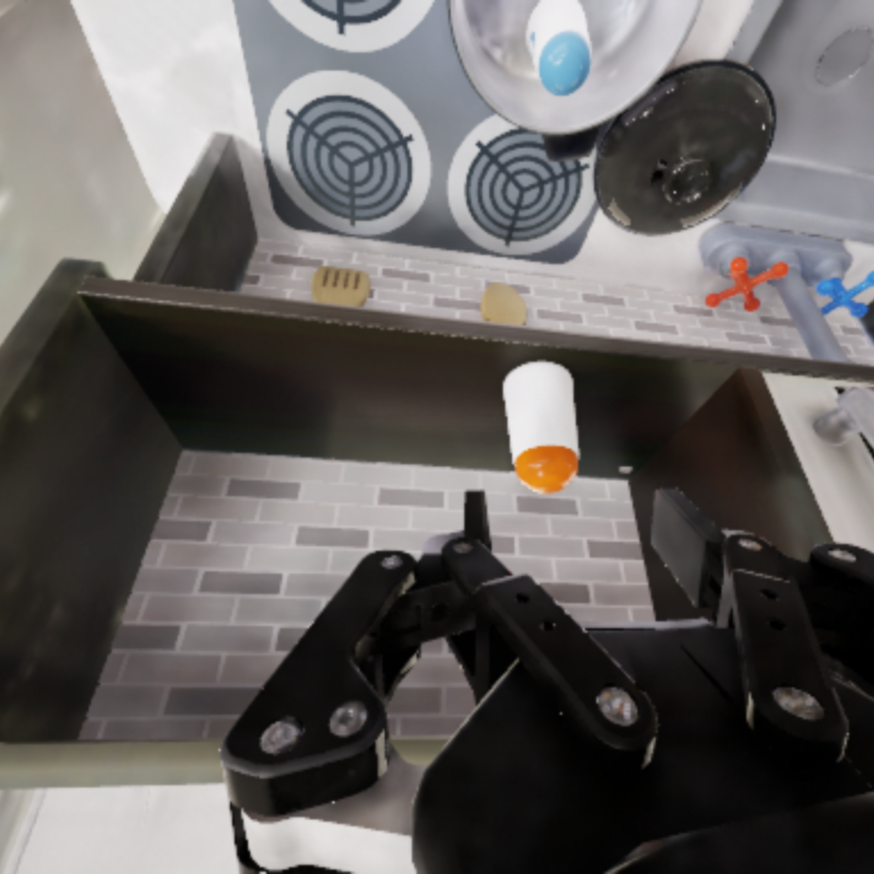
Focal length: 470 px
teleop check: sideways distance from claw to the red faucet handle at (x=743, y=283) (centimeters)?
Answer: Right by 18.1cm
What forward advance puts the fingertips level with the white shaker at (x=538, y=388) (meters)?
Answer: Approximately 0.057m
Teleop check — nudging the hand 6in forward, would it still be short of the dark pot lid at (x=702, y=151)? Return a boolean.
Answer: True
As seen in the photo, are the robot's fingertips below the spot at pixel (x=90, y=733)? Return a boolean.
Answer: False
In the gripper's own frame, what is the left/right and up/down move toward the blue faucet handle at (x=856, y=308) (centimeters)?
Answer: Right by 28.9cm and up by 6.7cm
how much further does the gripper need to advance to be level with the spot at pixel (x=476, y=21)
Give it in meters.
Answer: Approximately 0.176m
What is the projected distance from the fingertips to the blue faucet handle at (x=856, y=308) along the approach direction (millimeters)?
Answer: Approximately 254mm
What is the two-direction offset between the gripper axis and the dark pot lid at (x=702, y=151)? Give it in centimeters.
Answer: Right by 12.4cm and up by 17.1cm
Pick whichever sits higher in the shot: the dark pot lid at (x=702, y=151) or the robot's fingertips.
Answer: The dark pot lid at (x=702, y=151)
